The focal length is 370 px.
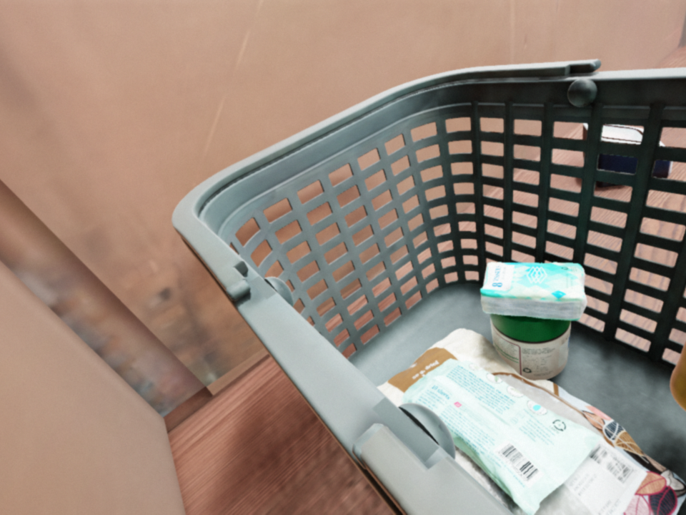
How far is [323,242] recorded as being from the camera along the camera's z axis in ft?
1.68

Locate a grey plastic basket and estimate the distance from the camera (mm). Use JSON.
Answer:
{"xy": [613, 385], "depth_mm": 323}

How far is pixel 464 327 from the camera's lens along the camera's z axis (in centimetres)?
42.3

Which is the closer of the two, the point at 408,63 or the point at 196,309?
the point at 196,309

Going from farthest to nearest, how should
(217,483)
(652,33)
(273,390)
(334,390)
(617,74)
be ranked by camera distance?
(652,33), (273,390), (217,483), (617,74), (334,390)

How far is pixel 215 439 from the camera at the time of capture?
0.43 meters

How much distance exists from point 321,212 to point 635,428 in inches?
15.23

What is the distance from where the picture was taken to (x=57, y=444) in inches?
10.08

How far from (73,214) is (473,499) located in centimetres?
38.1

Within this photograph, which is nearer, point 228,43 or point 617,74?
point 617,74

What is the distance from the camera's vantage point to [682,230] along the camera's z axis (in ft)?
1.57

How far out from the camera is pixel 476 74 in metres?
0.33

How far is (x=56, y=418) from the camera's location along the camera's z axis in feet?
0.89

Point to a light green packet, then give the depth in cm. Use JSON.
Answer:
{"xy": [538, 459], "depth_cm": 24.4}

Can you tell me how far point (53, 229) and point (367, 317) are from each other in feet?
1.20

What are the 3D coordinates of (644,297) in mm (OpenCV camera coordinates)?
(349, 46, 417)

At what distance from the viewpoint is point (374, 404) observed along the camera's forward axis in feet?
0.34

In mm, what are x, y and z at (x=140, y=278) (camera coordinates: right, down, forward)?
(-209, 22, 384)

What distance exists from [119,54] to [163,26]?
1.81 inches
